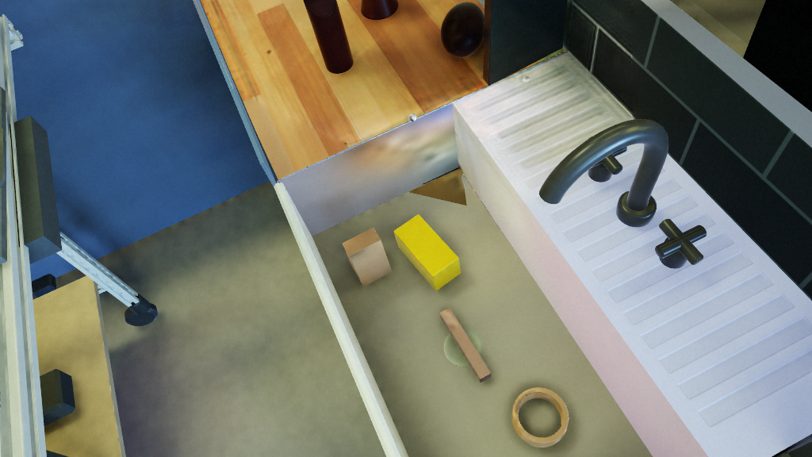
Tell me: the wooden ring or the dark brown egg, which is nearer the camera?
The wooden ring, it seems.

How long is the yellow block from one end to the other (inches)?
2.6 inches, roughly.

